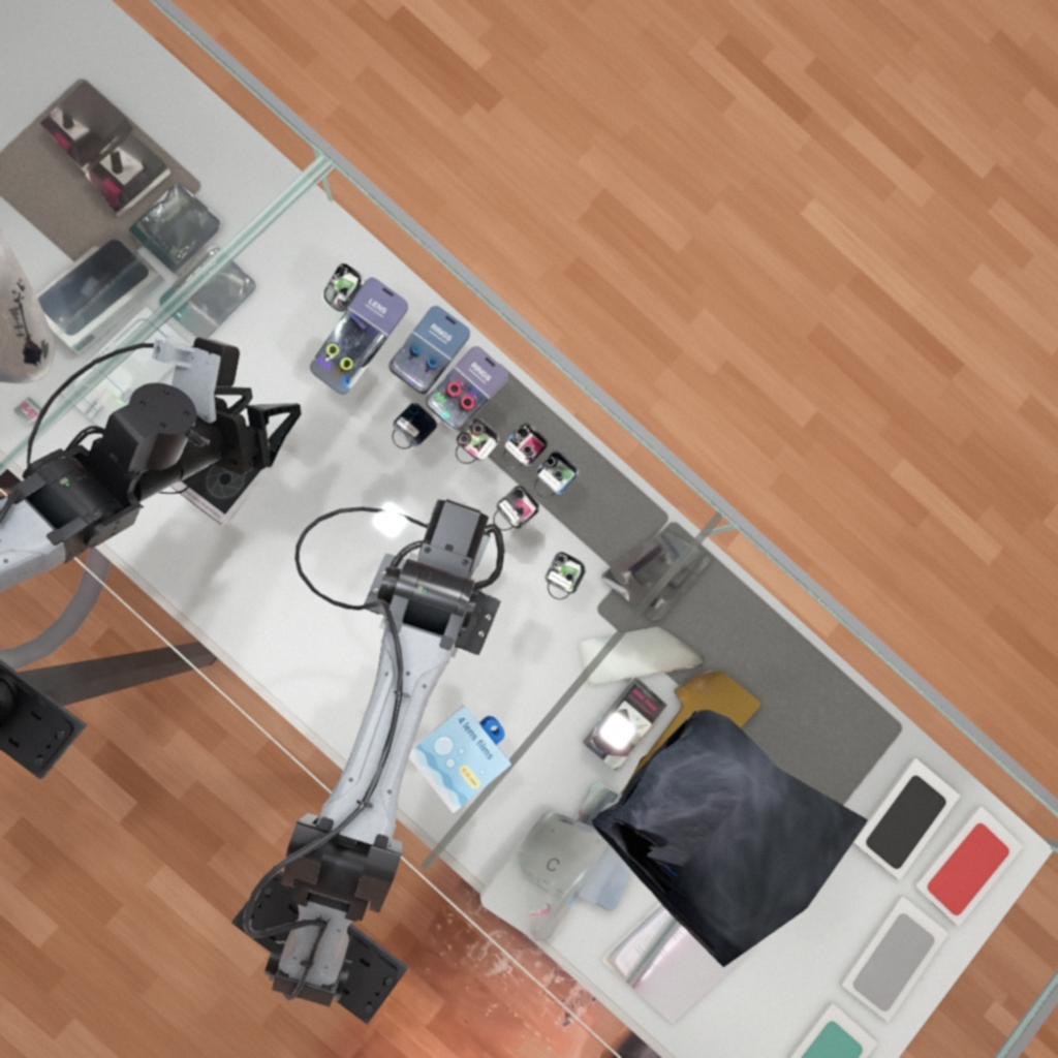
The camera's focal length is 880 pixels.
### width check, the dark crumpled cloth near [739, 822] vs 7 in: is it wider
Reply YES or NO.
YES

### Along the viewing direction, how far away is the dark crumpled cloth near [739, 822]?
around 44.0 in

